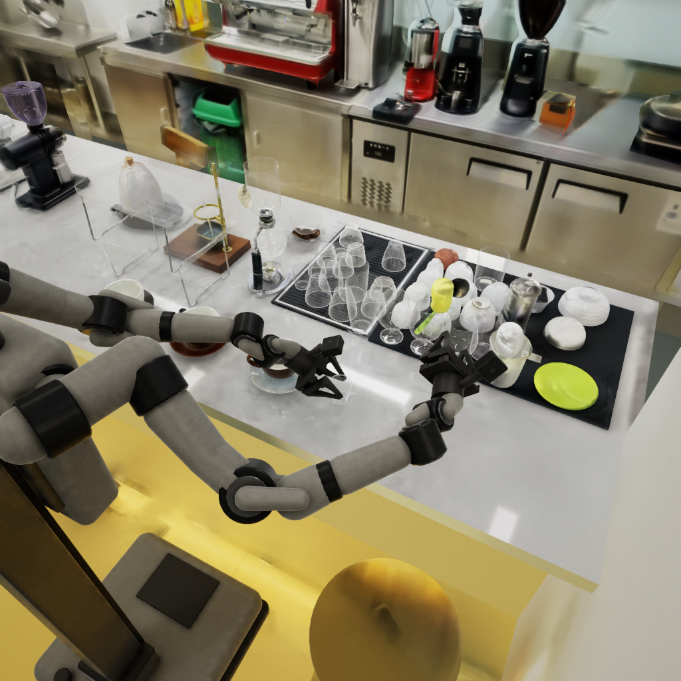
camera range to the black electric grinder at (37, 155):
1.77 m.
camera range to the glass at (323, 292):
1.46 m.
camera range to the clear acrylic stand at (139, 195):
1.38 m.
